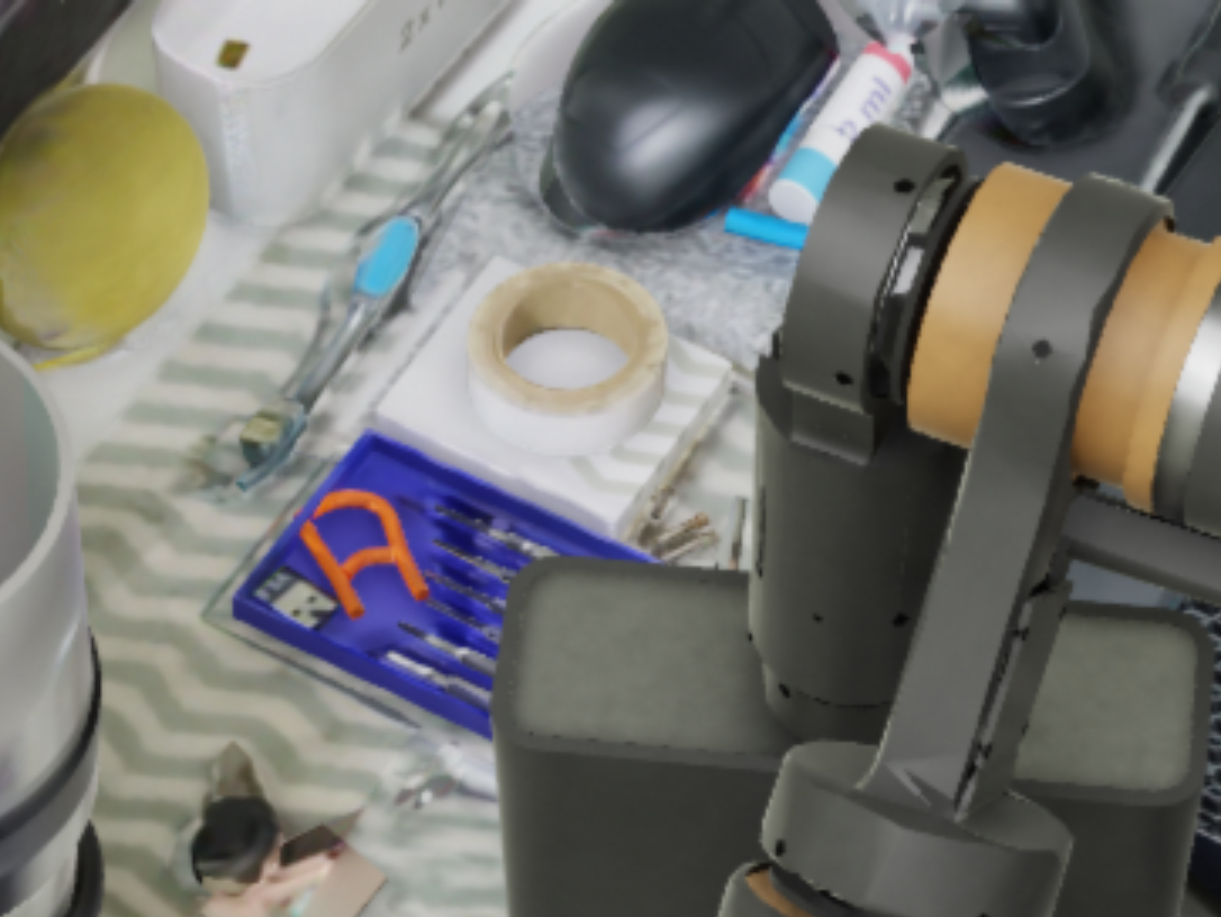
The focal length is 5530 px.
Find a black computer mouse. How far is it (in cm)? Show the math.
Position in the image: (672, 92)
Opposite edges: (557, 119), (795, 119)
Apparent size = 795 - 557 = 238 px
Physical size ~ 7.0 cm
Distance = focal length * physical size / apparent size = 5530 * 7.0 / 238 = 162.6 cm
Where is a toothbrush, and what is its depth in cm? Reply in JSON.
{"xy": [376, 274], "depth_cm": 152.2}
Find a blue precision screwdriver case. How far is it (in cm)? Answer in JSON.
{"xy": [396, 460], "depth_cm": 149.6}
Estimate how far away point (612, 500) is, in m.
1.476
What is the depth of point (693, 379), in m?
1.499
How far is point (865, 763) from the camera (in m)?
1.024
